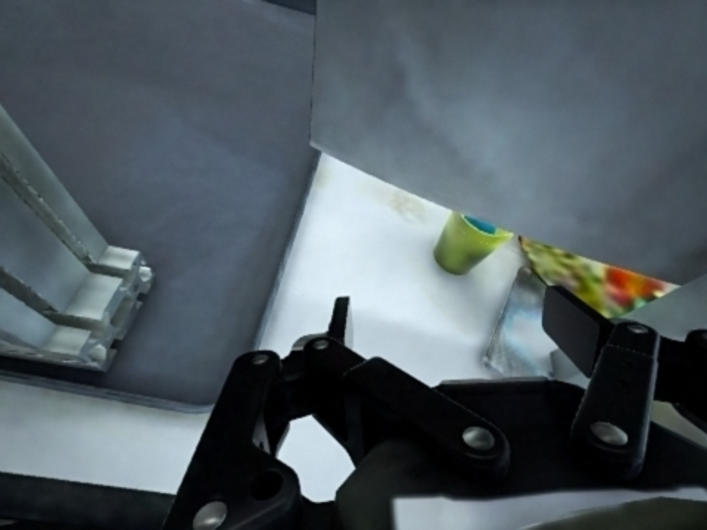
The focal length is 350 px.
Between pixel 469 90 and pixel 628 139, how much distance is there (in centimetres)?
8.1

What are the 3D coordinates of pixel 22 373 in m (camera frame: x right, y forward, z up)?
(-0.219, 0.242, -0.072)

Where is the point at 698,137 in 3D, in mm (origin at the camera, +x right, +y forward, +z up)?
(162, 154, 59)

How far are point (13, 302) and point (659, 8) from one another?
1.065 ft

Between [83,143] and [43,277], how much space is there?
0.685 ft

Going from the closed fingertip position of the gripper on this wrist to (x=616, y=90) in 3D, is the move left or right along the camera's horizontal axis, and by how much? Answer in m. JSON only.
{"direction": "right", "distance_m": 0.076}

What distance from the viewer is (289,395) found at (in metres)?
0.11

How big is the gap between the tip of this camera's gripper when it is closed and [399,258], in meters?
0.18

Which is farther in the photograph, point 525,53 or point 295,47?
point 295,47

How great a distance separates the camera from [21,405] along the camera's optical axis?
0.774ft

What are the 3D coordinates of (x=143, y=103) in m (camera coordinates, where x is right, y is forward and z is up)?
(-0.229, 0.393, 0.177)

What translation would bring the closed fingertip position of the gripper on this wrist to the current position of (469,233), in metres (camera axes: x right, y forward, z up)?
(0.054, 0.117, 0.042)

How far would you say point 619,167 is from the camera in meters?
0.17

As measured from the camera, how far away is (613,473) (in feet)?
0.20

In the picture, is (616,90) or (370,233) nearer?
(616,90)

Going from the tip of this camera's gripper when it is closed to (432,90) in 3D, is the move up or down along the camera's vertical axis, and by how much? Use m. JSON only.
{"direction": "up", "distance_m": 0.109}

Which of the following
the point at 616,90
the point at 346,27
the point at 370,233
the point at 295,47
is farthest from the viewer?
the point at 295,47

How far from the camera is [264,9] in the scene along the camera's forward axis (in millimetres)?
555

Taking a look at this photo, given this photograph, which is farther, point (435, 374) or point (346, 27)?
point (435, 374)

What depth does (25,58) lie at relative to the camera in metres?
0.41

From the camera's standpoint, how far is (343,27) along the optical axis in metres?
0.18

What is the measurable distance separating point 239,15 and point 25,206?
48.9 centimetres

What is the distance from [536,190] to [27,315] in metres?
0.30

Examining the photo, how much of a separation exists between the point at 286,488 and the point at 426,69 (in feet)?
0.61

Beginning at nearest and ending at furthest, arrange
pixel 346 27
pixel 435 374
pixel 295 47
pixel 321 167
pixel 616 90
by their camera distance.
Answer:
pixel 616 90
pixel 346 27
pixel 435 374
pixel 321 167
pixel 295 47

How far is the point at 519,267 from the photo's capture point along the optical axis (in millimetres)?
362

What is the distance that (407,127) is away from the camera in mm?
206
